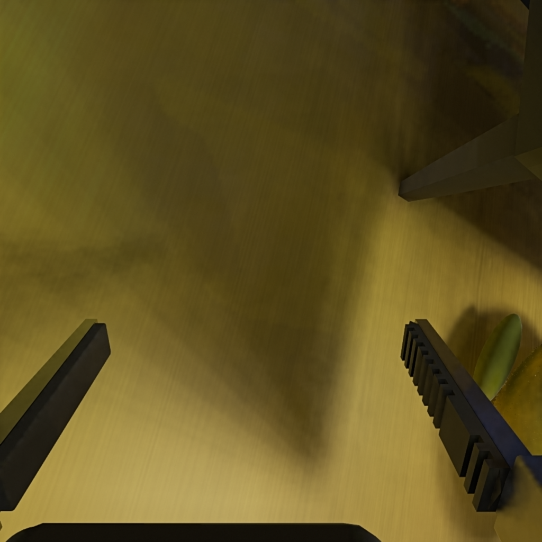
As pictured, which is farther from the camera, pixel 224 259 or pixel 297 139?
pixel 297 139

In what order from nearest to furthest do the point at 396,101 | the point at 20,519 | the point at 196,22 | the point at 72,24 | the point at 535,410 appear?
the point at 20,519, the point at 72,24, the point at 196,22, the point at 535,410, the point at 396,101

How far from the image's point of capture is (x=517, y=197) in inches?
18.19

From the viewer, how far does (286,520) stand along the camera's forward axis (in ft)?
0.861

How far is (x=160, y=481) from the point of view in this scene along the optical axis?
0.744ft

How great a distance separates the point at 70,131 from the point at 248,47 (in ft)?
0.480

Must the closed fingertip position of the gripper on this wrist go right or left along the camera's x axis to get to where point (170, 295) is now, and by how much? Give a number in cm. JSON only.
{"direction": "left", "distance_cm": 5.6}

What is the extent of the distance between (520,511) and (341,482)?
0.240m

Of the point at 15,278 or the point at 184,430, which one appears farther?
the point at 184,430

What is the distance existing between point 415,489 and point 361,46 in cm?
37.5

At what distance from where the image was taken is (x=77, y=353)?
0.110 meters

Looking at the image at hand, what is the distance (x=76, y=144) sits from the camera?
9.02 inches

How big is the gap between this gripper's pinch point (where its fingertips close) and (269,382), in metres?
0.152

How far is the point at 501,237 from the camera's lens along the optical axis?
0.434 m

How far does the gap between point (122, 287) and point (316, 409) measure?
156 mm

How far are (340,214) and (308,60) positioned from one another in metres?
0.127

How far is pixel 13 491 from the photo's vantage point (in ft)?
0.264

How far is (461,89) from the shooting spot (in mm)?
435

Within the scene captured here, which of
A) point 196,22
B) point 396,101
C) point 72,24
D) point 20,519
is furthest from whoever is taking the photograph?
point 396,101

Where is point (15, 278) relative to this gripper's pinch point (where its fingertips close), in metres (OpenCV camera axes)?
(-0.124, -0.017, 0.077)

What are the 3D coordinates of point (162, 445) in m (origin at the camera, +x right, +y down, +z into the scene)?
(-0.061, 0.098, 0.230)

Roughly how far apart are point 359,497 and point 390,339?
0.118m

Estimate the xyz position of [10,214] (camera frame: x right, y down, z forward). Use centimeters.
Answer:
(-13.3, -2.9, 20.8)

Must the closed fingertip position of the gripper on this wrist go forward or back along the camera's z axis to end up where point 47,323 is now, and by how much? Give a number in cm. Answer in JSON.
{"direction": "forward", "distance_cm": 8.2}

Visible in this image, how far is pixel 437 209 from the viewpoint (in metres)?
0.385

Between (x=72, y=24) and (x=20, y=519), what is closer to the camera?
(x=20, y=519)

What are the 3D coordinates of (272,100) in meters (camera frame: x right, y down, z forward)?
(0.001, -0.126, 0.304)
